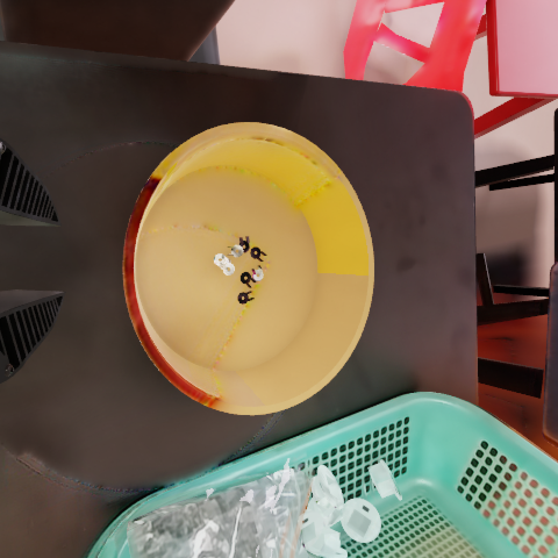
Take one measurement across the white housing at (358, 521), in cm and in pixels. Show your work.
Physical span ≈ 3.6 cm
Edges: (347, 533), (374, 506)
Apparent span = sqrt((374 - 347)^2 + (533 - 506)^2) = 38 px
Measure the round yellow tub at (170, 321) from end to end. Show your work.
Physical span ≈ 20.1 cm
Edges: (248, 122), (248, 415)
Apparent span = 415 - 122 = 293 px
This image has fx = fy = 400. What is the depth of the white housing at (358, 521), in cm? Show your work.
Depth = focal length * physical span / apparent span = 400 * 3.6 / 38 = 37.9 cm
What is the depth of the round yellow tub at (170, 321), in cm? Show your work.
Depth = focal length * physical span / apparent span = 400 * 20.1 / 293 = 27.4 cm
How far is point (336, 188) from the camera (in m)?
0.31
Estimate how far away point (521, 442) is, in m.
0.37
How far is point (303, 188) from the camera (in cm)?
32.8
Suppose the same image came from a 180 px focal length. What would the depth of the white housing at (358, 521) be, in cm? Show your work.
Depth = focal length * physical span / apparent span = 180 * 3.6 / 38 = 17.1 cm
